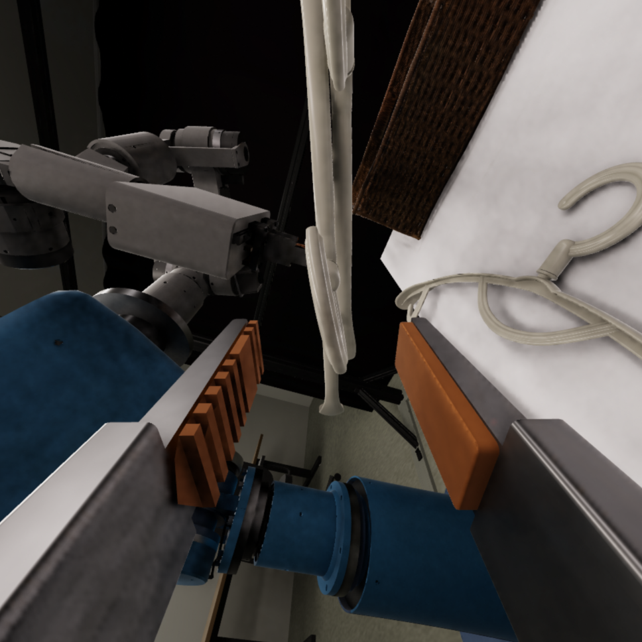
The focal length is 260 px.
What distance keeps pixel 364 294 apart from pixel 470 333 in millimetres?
1270

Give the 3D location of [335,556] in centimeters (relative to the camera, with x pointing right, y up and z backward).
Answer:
(1.9, -31.9, -35.9)

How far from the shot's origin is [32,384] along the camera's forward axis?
0.242 metres

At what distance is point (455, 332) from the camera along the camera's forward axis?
0.289 m

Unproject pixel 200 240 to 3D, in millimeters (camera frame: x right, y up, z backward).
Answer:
(-84, 57, -180)

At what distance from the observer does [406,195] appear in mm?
419

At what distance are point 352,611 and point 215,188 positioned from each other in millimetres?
681

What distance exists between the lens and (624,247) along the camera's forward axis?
155 millimetres

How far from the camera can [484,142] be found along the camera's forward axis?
1.119 feet

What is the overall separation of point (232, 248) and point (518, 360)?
0.239 metres

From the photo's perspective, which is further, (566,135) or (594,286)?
(566,135)

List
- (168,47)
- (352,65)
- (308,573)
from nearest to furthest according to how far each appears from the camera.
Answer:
(352,65)
(308,573)
(168,47)

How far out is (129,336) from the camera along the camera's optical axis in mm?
339

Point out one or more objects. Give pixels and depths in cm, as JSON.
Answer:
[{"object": "brown wicker basket", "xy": [444, 48], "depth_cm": 32.6}]

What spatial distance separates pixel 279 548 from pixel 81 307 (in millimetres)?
394

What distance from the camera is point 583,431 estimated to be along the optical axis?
0.151 meters

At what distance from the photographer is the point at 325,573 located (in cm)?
36.4

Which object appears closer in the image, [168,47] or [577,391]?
[577,391]
